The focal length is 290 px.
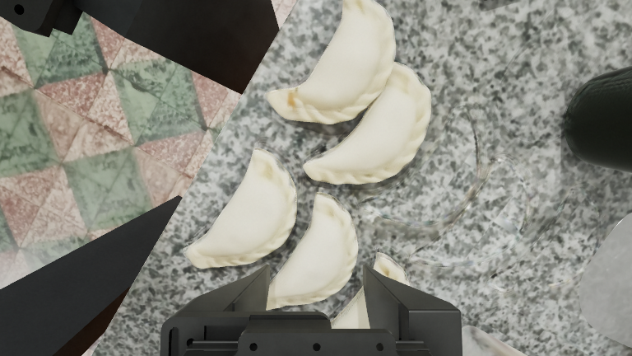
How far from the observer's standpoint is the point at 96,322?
1.772 feet

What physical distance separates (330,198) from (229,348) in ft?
0.410

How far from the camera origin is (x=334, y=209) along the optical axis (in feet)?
0.677

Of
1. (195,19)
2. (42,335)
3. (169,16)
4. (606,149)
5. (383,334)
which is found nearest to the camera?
(383,334)

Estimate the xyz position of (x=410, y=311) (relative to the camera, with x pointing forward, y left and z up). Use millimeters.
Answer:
(109, -36, -51)

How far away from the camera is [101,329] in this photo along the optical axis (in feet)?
1.975

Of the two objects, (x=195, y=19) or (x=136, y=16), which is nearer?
(x=136, y=16)

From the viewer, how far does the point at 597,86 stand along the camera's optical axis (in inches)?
7.65

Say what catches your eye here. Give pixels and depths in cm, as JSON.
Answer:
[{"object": "uncooked empanada", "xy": [381, 130], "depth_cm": 19.0}]

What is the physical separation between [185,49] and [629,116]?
34.3cm

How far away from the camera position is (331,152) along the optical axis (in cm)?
20.0

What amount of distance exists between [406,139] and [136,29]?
20.8 cm

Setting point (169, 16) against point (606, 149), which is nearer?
point (606, 149)

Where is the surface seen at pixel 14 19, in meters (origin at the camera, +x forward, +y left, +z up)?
(0.180, 0.189, 0.100)

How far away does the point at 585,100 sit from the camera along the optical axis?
198mm

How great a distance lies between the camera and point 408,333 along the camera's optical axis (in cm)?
10.9

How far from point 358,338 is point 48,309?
625 millimetres

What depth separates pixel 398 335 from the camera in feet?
0.382
